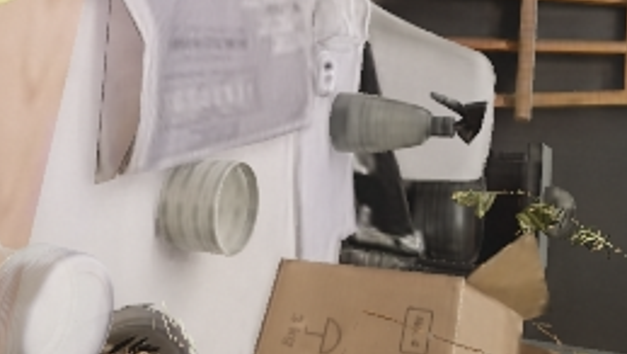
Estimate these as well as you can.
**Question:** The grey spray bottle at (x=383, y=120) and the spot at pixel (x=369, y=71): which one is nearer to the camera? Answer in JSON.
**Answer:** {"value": "grey spray bottle at (x=383, y=120)"}

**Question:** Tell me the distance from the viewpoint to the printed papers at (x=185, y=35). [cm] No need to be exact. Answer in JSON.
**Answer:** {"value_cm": 58}

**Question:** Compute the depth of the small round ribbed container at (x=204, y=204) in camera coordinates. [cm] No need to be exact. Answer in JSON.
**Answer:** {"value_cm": 58}

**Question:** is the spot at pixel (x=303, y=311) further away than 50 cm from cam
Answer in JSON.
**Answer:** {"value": true}

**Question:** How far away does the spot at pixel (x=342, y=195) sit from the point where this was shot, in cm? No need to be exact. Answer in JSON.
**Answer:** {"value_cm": 103}

